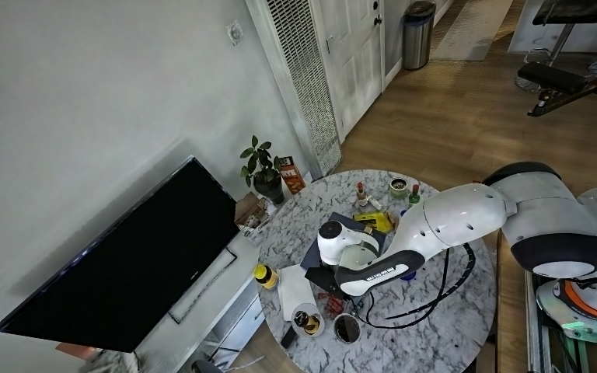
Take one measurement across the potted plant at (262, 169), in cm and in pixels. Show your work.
Actual span: about 24.0 cm
Endpoints: (241, 171), (282, 168)
Span in the image = sqrt((282 - 241)^2 + (171 - 168)^2) = 41 px
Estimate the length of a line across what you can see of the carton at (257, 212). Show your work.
Actual span: about 24.6 cm
Endpoints: (241, 229), (269, 201)
Span in the image = sqrt((269 - 241)^2 + (229 - 201)^2) = 40 px
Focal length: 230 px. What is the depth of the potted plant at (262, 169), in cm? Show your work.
Depth = focal length * actual span / span in the image = 230 * 24.0 / 41 = 134.6 cm
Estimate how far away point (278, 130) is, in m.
1.88
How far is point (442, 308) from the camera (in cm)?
90.0
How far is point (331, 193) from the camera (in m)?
1.39
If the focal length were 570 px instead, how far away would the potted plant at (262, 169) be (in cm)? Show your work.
Depth = focal length * actual span / span in the image = 570 * 24.0 / 41 = 333.7 cm
